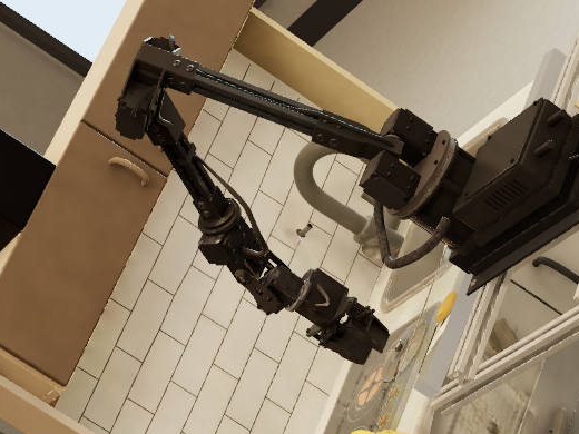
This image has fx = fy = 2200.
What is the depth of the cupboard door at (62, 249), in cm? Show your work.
True size ≈ 11.5 cm
Edges: (24, 229), (117, 278)
Size in the image = √((117 - 24)² + (278 - 229)²) = 105 px
Distance = focal length × true size / size in the image = 2200 × 11.5 / 105 = 241.0 cm
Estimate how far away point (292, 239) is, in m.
2.655
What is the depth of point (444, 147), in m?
2.145
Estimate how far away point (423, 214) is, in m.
2.159
